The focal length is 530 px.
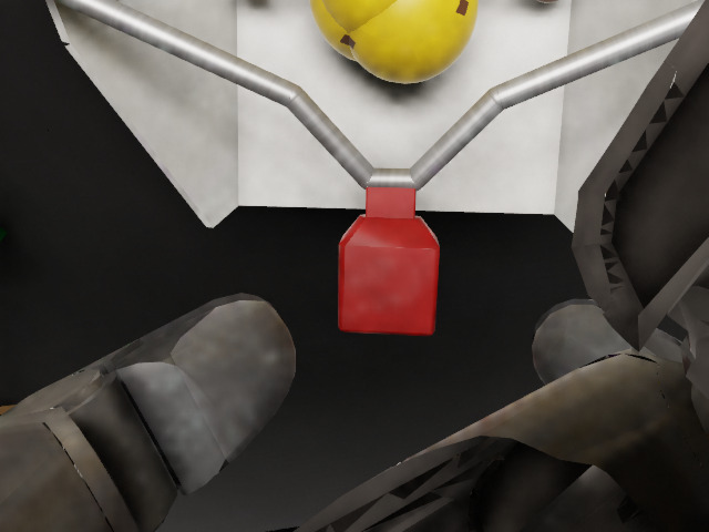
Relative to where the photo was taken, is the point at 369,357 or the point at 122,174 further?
the point at 369,357

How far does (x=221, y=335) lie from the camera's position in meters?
0.063

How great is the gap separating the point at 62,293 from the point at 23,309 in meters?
0.022

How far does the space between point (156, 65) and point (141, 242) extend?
8.4 centimetres

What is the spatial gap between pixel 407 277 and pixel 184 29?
2.50 inches

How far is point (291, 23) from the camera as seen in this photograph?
0.354 feet

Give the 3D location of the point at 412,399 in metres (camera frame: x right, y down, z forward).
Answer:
(0.024, 0.054, 0.218)

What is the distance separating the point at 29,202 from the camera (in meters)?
0.161

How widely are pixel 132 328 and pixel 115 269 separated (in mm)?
31

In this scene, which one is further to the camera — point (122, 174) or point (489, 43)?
point (122, 174)

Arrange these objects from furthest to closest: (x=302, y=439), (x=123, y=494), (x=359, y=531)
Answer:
(x=302, y=439)
(x=123, y=494)
(x=359, y=531)

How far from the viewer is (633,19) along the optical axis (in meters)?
0.093

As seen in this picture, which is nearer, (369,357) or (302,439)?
(369,357)

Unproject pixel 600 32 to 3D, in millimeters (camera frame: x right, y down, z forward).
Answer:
(45, -43, 98)

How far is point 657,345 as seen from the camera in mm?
70

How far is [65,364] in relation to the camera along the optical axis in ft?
0.726

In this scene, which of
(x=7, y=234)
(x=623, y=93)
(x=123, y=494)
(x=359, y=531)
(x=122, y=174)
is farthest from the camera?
(x=7, y=234)

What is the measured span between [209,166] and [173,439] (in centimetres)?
6.3

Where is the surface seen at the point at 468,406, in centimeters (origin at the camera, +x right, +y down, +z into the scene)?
(4.6, 5.7, 21.8)

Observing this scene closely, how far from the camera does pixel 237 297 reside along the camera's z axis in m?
0.077

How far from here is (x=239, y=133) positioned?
0.112 metres

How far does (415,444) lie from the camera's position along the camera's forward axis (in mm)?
243

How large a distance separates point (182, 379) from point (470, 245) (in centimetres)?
11.5
